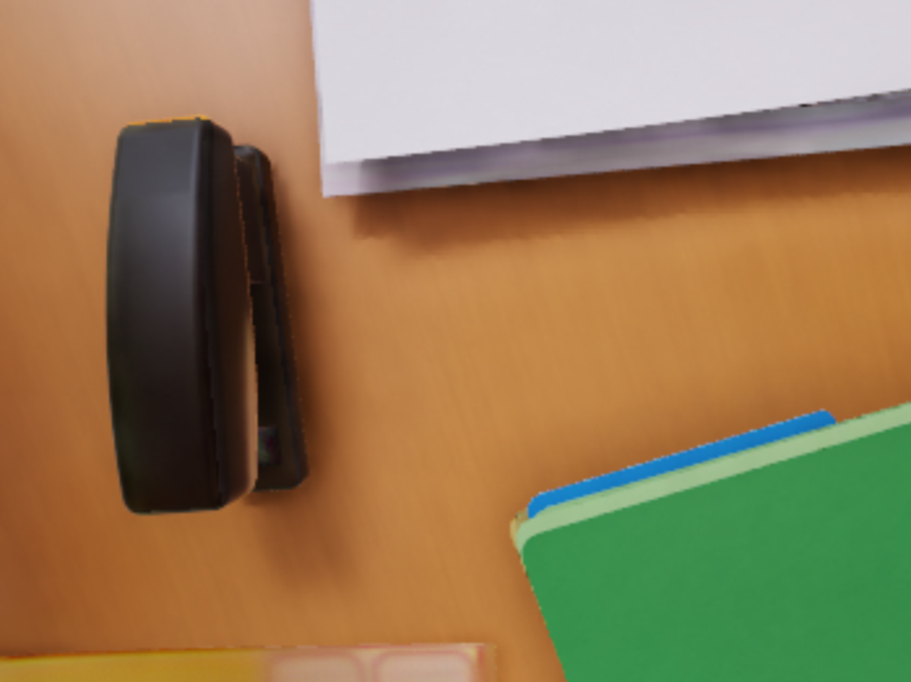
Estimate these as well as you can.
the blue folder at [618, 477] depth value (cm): 16.6
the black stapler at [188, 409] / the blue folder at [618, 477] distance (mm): 126
